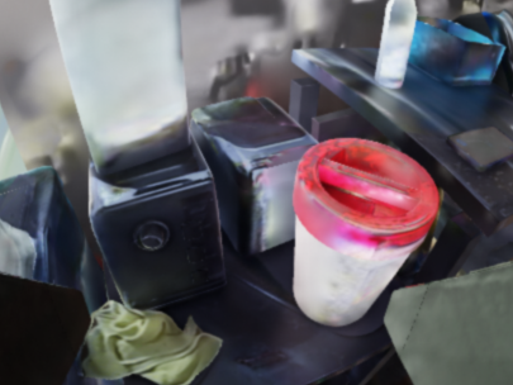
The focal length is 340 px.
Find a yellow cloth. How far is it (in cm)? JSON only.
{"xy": [156, 336], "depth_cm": 43.3}
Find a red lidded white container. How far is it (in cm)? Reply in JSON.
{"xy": [340, 298], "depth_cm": 40.7}
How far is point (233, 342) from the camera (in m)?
0.468
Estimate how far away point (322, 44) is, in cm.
89.0
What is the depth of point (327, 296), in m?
0.417
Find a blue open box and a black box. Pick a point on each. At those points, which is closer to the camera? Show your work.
Blue open box: at (431, 38), depth ~ 59.5 cm
Black box: at (160, 215), depth ~ 40.9 cm
Depths: 40.9 < 59.5
Answer: black box
